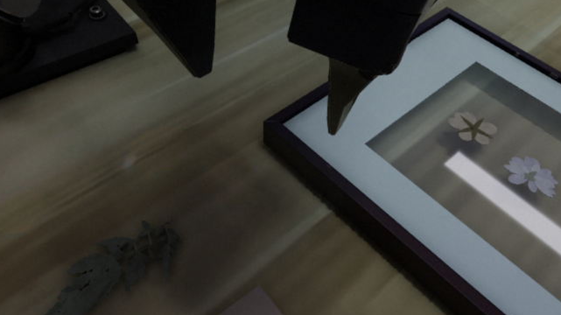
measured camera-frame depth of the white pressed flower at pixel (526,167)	272 mm
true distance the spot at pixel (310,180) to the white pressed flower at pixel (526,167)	151 mm
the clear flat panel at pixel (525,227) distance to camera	245 mm
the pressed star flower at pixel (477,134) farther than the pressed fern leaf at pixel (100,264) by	51 mm
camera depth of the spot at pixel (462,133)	289 mm
